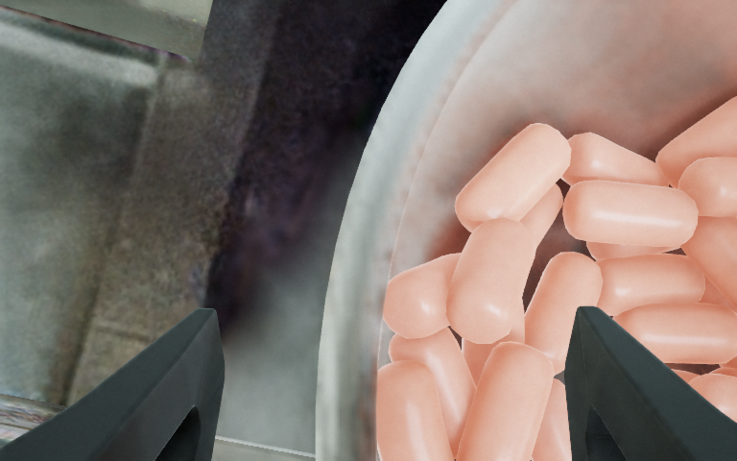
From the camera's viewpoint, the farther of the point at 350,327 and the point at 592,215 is the point at 592,215.
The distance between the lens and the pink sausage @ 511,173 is 21.8 cm.
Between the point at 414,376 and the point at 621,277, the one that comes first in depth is the point at 414,376.
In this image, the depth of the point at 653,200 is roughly 22.6 cm.
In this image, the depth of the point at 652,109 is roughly 24.8 cm.
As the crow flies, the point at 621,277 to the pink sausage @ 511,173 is 5.1 cm.
